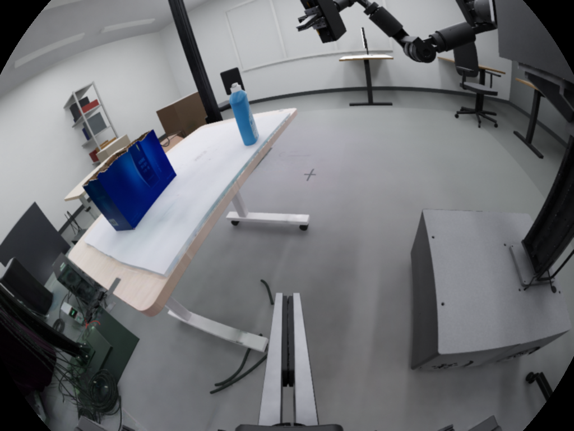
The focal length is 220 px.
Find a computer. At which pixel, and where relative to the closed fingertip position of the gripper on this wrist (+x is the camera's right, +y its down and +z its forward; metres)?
(60, 268), offset (-1.669, 0.338, 0.854)

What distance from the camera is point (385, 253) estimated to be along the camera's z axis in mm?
1012

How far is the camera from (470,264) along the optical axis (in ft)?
1.703

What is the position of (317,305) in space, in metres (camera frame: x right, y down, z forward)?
(0.133, 0.393, 0.902)

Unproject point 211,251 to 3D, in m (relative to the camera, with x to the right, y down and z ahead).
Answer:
(-0.472, 0.221, 1.301)

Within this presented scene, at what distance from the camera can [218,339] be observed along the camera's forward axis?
86.0cm

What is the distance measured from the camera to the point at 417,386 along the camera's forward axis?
1.728ft

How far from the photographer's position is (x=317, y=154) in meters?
1.916

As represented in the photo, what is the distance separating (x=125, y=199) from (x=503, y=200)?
77.79 inches

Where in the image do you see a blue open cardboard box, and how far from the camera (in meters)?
(116, 192), 0.409 meters

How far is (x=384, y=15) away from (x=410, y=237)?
1.010 m

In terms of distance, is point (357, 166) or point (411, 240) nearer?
point (411, 240)

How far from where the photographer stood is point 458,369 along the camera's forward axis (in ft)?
1.664

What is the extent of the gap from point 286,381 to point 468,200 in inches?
62.15

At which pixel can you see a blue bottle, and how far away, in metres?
[244, 119], 0.596 metres

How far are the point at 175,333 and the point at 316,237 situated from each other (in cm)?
92.2

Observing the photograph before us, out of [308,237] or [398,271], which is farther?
[308,237]

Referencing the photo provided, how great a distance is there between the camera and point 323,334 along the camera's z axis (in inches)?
31.30

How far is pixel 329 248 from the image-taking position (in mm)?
1121

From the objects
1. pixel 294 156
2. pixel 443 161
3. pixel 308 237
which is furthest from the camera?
pixel 294 156
